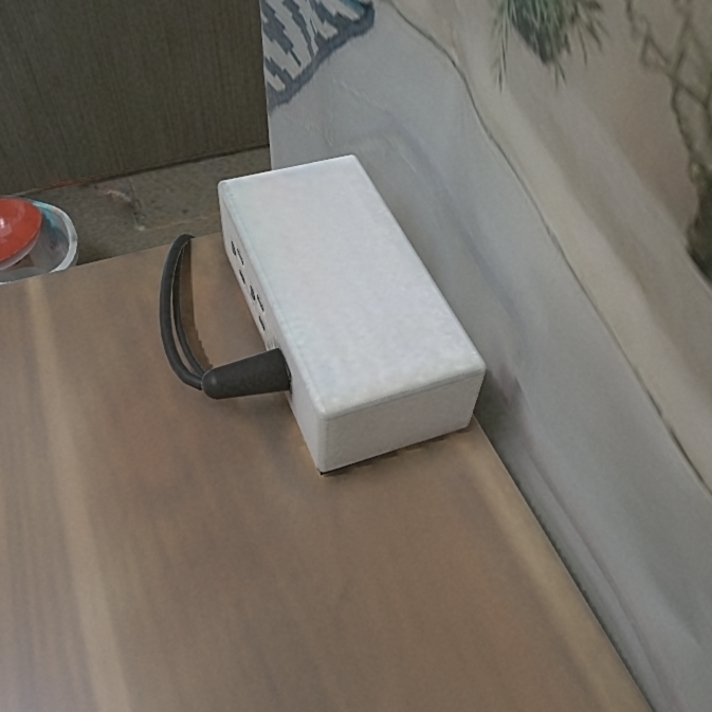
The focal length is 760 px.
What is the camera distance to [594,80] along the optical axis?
20.0cm

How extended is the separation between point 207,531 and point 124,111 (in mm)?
1549

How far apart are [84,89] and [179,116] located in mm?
213

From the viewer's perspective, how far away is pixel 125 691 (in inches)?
10.22

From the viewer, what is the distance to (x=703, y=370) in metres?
0.19

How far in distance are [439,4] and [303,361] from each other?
0.569ft

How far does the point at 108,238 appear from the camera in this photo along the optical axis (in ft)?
5.36

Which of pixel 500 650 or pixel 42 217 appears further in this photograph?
pixel 42 217

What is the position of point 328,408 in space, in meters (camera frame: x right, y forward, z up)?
(-0.010, 0.276, -0.019)

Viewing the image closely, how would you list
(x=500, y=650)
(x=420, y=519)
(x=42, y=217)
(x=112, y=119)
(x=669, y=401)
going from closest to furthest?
(x=669, y=401) → (x=500, y=650) → (x=420, y=519) → (x=42, y=217) → (x=112, y=119)

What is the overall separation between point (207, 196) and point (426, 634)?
61.66 inches

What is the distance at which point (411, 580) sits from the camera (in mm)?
287

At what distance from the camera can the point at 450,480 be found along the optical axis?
1.028 ft

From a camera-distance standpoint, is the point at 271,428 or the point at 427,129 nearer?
the point at 271,428

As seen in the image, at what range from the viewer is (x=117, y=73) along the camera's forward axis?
1.58 meters

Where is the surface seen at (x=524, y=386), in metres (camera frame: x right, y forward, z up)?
(0.073, 0.326, -0.013)

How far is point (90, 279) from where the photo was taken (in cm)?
37.7
